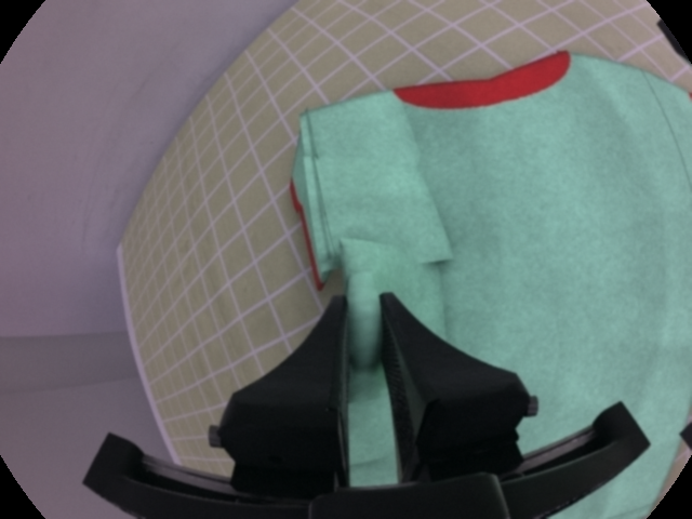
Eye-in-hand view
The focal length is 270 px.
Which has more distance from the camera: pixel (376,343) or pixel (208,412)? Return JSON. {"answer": "pixel (208,412)"}
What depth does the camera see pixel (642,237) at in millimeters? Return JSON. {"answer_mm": 99}
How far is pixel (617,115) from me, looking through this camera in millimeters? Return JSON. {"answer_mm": 103}
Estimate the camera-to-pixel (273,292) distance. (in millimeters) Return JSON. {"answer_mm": 240}
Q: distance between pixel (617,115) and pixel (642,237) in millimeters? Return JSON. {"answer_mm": 87}
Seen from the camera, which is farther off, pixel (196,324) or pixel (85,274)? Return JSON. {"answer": "pixel (85,274)"}
